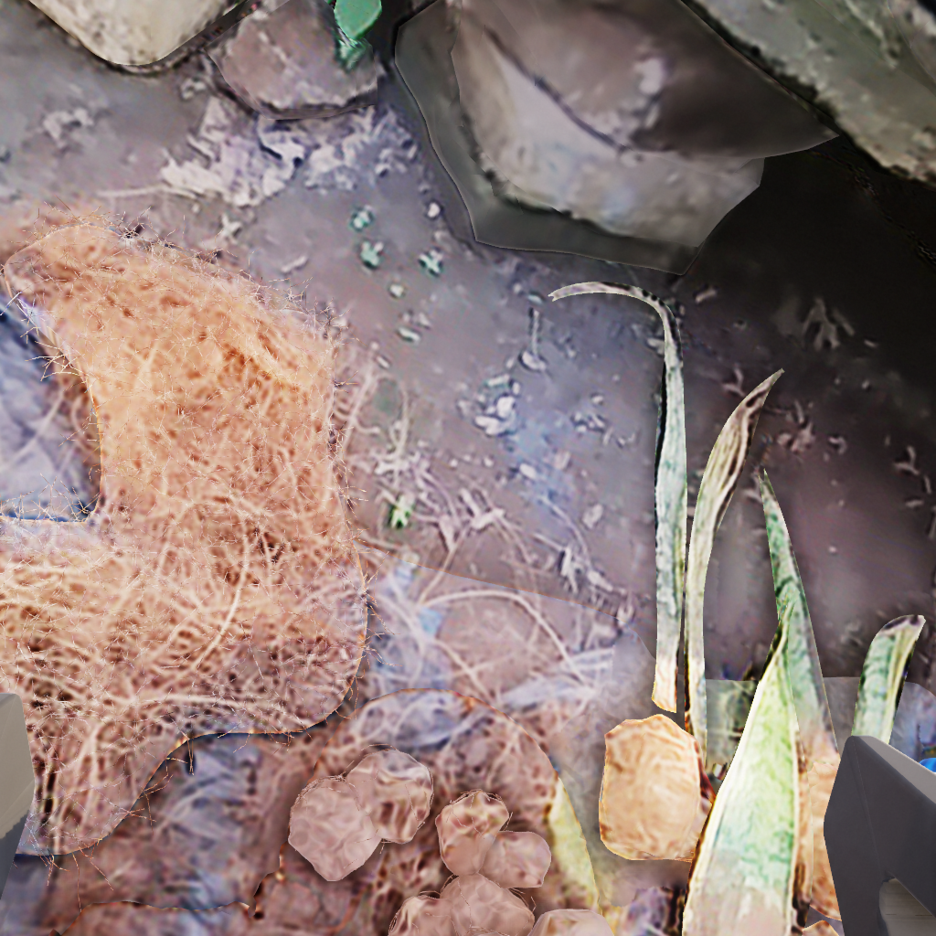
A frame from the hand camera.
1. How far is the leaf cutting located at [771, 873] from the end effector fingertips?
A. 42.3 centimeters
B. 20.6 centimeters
A
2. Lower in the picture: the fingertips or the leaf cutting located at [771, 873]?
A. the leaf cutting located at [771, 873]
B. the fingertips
A
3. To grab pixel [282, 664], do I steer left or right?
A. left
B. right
A
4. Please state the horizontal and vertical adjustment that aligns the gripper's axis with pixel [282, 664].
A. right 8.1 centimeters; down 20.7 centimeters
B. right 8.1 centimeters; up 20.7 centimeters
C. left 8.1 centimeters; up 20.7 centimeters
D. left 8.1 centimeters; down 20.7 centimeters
D
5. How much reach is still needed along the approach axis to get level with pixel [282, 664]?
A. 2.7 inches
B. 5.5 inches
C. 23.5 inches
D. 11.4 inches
D
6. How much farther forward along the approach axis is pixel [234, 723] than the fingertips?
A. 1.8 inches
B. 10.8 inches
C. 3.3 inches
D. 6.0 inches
B
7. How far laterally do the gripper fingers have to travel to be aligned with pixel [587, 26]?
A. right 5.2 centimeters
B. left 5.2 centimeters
A
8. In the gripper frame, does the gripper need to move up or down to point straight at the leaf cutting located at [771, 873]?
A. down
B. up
A
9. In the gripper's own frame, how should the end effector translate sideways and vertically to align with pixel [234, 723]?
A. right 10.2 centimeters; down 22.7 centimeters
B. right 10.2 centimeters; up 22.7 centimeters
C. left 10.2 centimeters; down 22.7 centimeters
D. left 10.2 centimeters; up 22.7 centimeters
C
